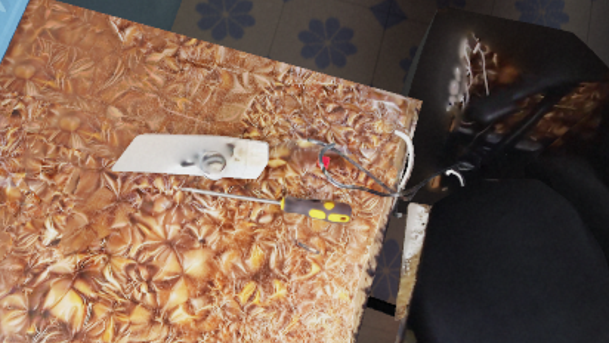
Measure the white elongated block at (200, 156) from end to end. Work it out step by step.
Physical size: about 20.6 cm
Edges: (124, 151), (267, 161)
Apparent size = sqrt((267 - 124)^2 + (161 - 151)^2) = 143 px
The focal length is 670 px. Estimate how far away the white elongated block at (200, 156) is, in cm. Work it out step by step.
Distance from the camera = focal length * physical size / apparent size = 670 * 20.6 / 143 = 96.5 cm
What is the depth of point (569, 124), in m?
1.75
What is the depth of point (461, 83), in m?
1.64
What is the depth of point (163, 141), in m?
0.97
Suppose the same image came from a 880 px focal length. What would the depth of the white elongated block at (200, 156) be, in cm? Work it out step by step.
Distance from the camera = focal length * physical size / apparent size = 880 * 20.6 / 143 = 126.8 cm
